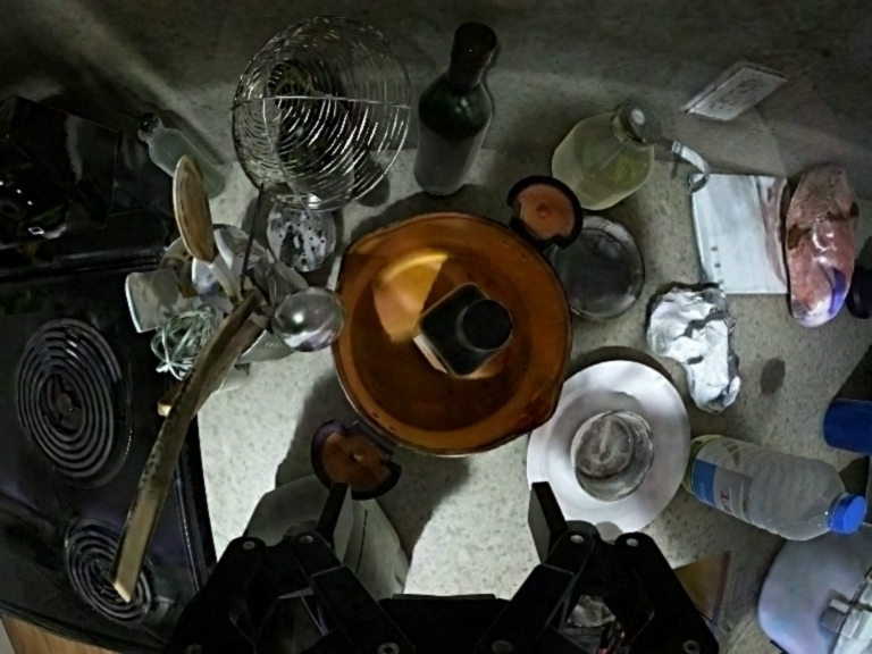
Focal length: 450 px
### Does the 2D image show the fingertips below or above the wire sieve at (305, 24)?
The fingertips appear below the wire sieve at (305, 24) in the 2D image.

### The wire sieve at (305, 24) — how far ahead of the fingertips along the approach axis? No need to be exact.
Close to 4 inches.

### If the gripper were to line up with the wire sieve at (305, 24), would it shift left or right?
Going by the photo, left.

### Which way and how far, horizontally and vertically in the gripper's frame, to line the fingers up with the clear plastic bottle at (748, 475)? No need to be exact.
It's 14 inches to the right and 5 inches down in the gripper's frame.

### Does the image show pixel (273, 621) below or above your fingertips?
Pixel (273, 621) appears below the fingertips in the image.

